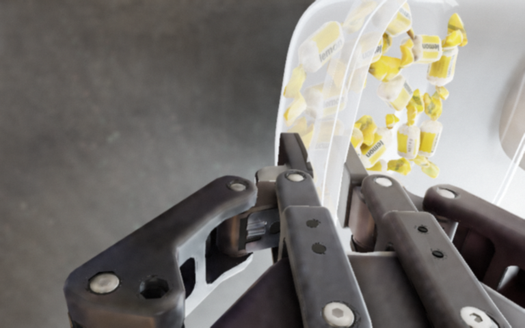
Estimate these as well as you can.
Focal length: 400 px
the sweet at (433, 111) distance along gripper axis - 81 mm
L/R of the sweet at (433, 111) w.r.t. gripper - right
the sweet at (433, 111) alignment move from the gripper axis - right 89 mm, down 11 mm
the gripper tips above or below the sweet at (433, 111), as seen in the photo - below
